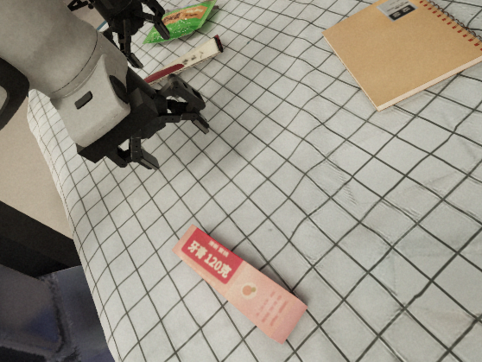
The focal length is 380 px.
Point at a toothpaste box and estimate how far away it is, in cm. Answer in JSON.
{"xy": [209, 263], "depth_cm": 46.7}
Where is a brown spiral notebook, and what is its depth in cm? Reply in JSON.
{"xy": [395, 68], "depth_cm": 52.7}
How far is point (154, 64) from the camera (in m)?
0.904
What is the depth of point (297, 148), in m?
0.540
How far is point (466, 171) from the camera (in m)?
0.414
